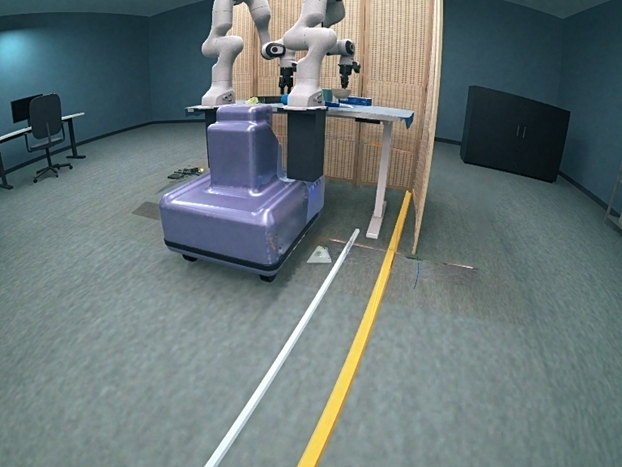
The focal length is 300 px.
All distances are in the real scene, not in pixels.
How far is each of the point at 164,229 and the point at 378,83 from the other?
1.879m

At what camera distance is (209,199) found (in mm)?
1269

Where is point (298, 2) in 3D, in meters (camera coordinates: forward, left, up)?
(2.004, 0.104, 1.923)

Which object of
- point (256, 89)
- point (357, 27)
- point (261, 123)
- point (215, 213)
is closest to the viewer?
point (215, 213)

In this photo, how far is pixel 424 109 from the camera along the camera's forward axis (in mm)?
2099

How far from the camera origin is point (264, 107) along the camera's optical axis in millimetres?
1277

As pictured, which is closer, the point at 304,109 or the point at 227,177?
the point at 304,109

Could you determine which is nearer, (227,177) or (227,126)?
(227,126)

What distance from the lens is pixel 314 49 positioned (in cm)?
115.7

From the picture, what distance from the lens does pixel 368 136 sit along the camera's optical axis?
7.759ft

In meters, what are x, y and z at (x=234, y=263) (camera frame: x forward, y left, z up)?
(1.241, 0.322, -0.124)

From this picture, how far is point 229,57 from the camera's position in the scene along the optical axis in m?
1.329

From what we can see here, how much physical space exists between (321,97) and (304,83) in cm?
11.3

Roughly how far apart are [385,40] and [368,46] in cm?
14.6

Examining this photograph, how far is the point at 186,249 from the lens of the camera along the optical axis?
1306 mm

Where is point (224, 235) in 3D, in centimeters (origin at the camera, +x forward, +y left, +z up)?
(119.7, 35.1, -0.8)

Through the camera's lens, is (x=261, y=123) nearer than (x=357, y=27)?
Yes

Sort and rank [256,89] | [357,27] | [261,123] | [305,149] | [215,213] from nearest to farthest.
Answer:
[215,213] → [261,123] → [305,149] → [357,27] → [256,89]

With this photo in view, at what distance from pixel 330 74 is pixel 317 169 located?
1.251 metres

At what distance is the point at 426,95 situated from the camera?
6.700 ft

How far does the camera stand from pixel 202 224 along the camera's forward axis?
3.975ft

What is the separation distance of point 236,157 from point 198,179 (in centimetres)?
32.7

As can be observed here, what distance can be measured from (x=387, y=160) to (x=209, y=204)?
3.631 ft
